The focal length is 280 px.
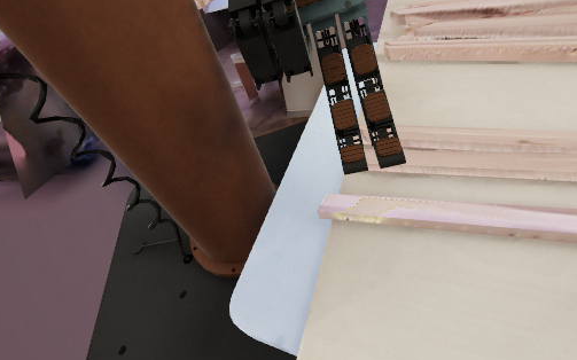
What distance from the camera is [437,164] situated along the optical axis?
0.28m

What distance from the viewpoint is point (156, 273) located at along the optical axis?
0.48 metres

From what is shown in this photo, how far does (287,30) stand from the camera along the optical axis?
0.593 feet

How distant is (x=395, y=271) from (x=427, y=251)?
0.104 ft

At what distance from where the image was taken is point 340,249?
0.871 feet

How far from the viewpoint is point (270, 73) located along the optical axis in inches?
8.41

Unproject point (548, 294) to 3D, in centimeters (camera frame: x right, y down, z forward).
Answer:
(17.6, 7.6, 21.2)

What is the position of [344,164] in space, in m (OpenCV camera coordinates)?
(0.045, -0.013, 0.237)

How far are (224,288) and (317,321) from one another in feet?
0.80

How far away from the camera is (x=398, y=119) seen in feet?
1.17

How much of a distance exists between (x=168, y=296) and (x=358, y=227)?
0.34 metres

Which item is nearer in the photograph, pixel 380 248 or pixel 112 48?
pixel 112 48

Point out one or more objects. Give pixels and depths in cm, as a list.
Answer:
- pale wooden strip [477, 221]: 24.1 cm

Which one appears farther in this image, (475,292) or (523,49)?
(523,49)

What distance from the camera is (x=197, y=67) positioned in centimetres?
25.0

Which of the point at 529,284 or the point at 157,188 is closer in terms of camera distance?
the point at 529,284

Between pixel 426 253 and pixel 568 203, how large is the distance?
12.0cm

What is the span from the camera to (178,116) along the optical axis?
25.3cm
